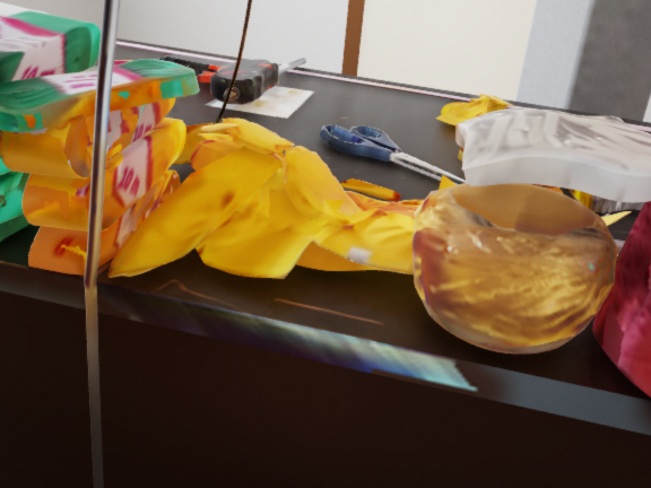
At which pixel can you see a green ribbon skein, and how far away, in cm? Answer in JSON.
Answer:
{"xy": [26, 114], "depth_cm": 31.6}

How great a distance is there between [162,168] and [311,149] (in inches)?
6.70

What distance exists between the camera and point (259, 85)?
65.4cm

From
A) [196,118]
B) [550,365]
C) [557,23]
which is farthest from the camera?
[557,23]

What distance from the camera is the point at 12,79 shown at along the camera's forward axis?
1.147 ft

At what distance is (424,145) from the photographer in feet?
1.966

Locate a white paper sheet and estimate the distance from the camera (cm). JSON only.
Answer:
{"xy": [287, 98], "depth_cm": 67.9}

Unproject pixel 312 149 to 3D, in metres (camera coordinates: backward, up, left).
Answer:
(-0.565, 0.074, 0.010)

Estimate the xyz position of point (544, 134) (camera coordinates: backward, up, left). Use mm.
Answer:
(-309, 47, -94)

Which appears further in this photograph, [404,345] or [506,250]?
[404,345]

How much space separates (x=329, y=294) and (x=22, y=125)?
0.537ft

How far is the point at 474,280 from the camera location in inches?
12.36

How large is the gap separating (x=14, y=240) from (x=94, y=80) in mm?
105

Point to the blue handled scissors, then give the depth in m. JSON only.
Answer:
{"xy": [380, 146], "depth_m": 0.563}

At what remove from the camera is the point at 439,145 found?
60.3 centimetres

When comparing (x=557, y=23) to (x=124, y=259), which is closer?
(x=124, y=259)

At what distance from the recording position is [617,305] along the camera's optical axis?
0.326 m

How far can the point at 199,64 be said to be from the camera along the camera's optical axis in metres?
0.692

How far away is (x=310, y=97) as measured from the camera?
0.694 m

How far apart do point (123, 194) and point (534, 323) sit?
21.4 centimetres
